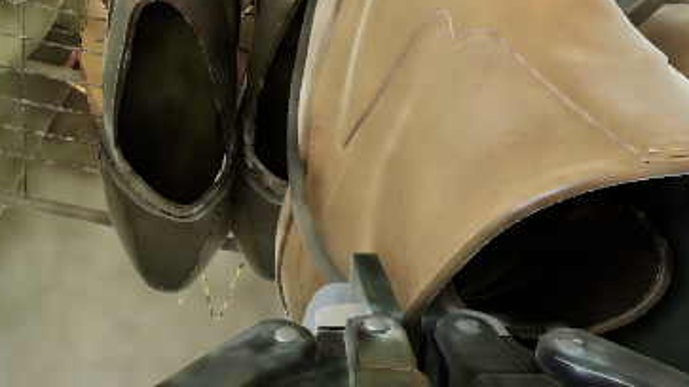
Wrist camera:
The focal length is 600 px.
* **the brown shoe seen at <454, 35> observed depth:** 15.6 cm
* **the dark loafer seen at <185, 133> camera distance:** 41.2 cm
* **the brown shoe seen at <454, 35> to the dark loafer seen at <185, 133> dist:** 29.2 cm
* **depth diff pixel <511, 313> - pixel <644, 90>:** 6.9 cm
* **dist pixel <57, 21> to pixel <558, 25>:** 97.4 cm
* **depth reading for pixel <558, 25>:** 14.6 cm
* **more distant: pixel <680, 336> or pixel <38, 207>:** pixel <38, 207>
